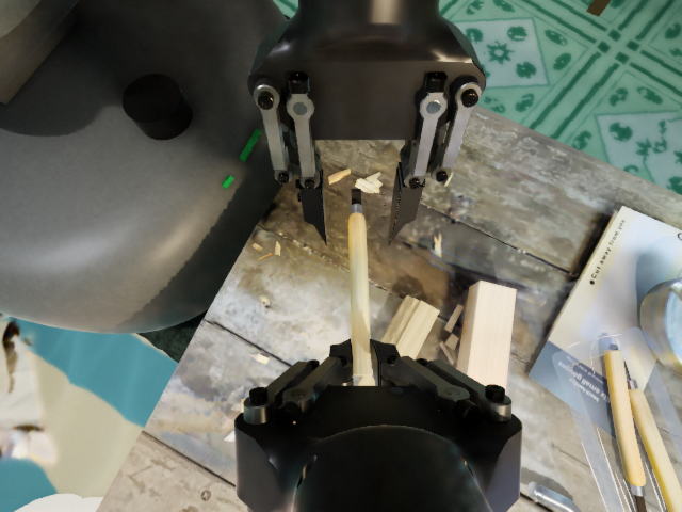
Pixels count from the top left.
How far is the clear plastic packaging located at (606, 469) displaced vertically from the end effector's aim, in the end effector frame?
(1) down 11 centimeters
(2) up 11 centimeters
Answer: 1
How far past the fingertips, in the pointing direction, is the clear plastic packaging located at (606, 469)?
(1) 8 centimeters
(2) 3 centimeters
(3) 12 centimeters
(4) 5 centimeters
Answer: 2
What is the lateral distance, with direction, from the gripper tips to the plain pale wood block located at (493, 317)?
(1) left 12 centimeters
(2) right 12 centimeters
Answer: 2
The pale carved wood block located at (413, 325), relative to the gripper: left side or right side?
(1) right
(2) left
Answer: 1
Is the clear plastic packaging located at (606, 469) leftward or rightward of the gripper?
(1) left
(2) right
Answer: 2
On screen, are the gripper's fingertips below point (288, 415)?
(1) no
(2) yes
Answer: 1
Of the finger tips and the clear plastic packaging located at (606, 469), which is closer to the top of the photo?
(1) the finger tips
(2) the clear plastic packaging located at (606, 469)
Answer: 1
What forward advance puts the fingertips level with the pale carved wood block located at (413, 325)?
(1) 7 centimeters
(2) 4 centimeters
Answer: 1
